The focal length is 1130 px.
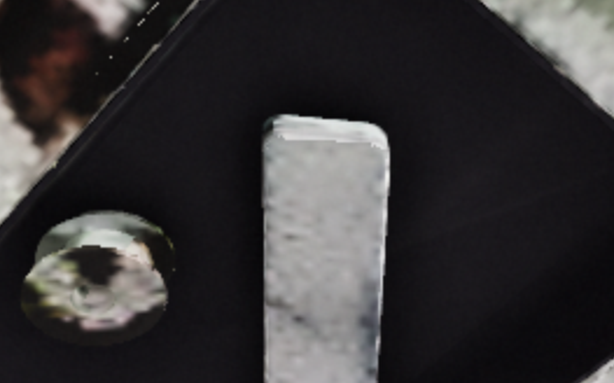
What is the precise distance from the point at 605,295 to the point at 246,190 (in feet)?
0.158

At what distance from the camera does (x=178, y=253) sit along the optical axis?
0.504 feet

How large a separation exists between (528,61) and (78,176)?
0.195 feet

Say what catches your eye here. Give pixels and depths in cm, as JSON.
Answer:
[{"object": "grey rectangular bar", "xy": [335, 260], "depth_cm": 14.5}, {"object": "bobbin", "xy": [92, 286], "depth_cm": 15.1}]

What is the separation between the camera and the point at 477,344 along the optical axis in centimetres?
15.7

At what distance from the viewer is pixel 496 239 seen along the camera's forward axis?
0.151 m

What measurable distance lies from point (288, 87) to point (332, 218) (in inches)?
0.68

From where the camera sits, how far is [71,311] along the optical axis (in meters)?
0.146

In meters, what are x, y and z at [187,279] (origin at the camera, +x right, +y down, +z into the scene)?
(-0.016, 0.012, 0.156)

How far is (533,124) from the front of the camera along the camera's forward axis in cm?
14.2

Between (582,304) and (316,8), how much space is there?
0.169 feet

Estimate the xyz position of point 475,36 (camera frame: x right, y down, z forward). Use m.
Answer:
(0.020, -0.019, 0.136)

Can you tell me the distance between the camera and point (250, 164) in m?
0.146

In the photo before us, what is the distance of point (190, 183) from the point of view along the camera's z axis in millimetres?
148

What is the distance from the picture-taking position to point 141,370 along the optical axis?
16.5cm
